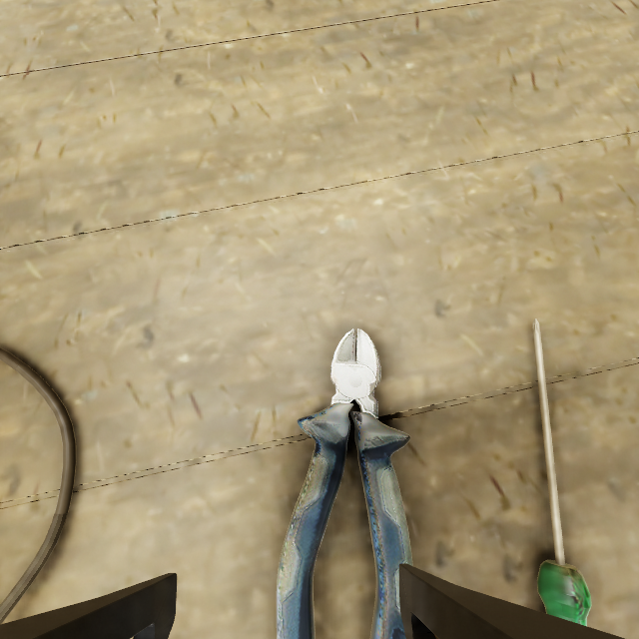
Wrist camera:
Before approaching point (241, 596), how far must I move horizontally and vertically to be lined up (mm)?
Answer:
To aim the arm at point (241, 596), jog it 27 millimetres to the left and 39 millimetres down.
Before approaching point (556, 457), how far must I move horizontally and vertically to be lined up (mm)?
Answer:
To aim the arm at point (556, 457), jog it 137 millimetres to the right and 22 millimetres up.
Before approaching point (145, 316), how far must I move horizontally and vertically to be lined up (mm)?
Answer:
To aim the arm at point (145, 316), jog it 94 millimetres to the left and 100 millimetres up.
